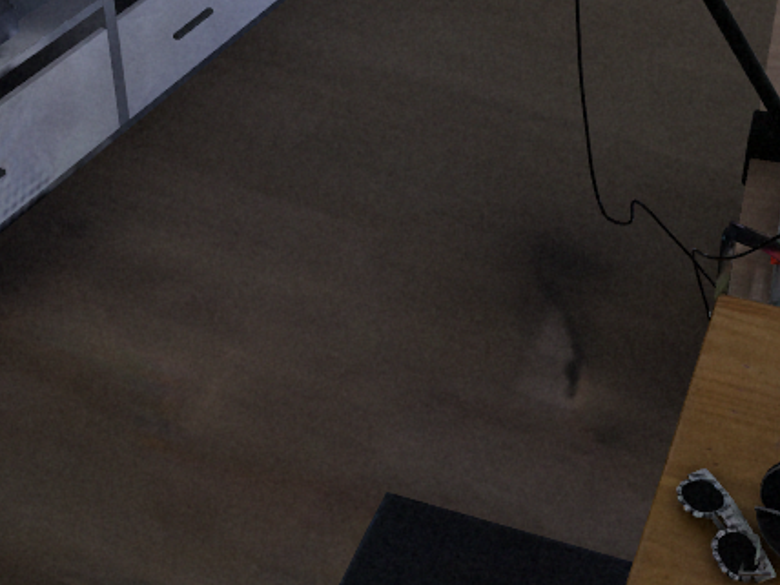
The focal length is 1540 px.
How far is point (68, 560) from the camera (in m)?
2.50
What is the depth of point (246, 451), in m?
2.70
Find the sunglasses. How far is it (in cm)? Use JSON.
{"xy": [708, 492], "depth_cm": 137.7}
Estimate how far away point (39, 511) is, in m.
2.58
